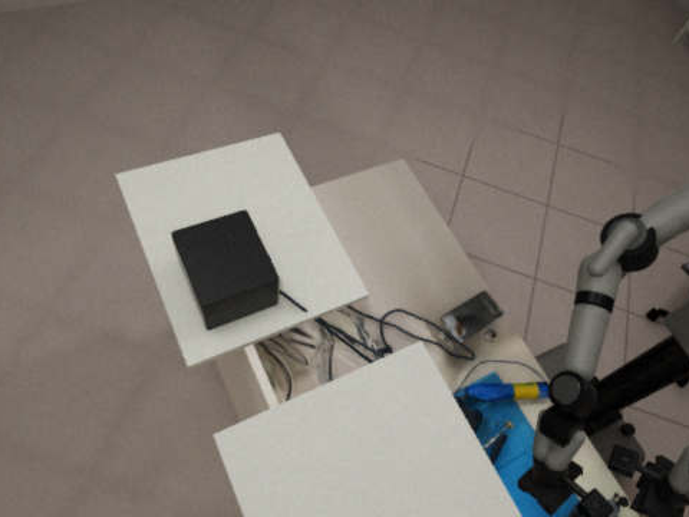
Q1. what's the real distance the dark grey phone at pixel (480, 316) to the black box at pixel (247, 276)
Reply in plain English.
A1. Around 61.0 cm, point to point.

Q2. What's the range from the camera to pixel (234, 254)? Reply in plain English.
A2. Roughly 91.7 cm from the viewpoint.

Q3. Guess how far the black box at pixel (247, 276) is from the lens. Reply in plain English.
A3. 90.0 cm.

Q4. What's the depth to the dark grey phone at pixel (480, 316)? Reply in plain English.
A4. 127.1 cm or so.

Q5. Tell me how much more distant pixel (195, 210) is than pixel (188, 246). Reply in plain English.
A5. 15.0 cm.

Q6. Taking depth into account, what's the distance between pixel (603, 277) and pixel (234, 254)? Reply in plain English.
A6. They're about 61.7 cm apart.

